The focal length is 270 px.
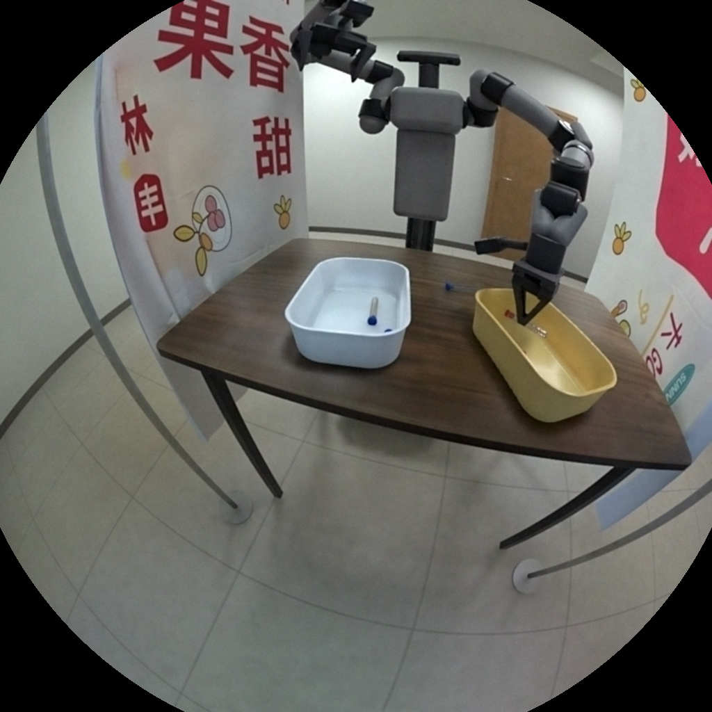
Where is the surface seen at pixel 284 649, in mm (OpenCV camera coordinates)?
(-219, 899, 462)

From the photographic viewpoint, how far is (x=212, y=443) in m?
1.050

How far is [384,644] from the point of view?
48.9 cm

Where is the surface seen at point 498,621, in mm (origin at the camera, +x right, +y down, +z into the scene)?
(471, 875, 498)

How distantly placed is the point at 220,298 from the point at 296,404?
810mm

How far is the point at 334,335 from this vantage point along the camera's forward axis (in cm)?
31.5

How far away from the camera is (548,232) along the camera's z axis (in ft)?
0.895

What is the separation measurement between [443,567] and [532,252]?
93.6cm

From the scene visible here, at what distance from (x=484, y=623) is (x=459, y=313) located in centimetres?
97.5

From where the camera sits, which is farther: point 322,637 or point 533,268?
point 322,637

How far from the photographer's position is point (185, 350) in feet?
1.255

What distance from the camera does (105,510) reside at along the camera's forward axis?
70.1 centimetres

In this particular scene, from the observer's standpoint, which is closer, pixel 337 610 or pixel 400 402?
pixel 400 402

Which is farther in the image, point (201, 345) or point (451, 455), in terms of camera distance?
point (451, 455)

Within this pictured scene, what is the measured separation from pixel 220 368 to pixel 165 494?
3.112 ft

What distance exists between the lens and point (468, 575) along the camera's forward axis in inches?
25.73

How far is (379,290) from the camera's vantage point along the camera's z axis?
513 millimetres
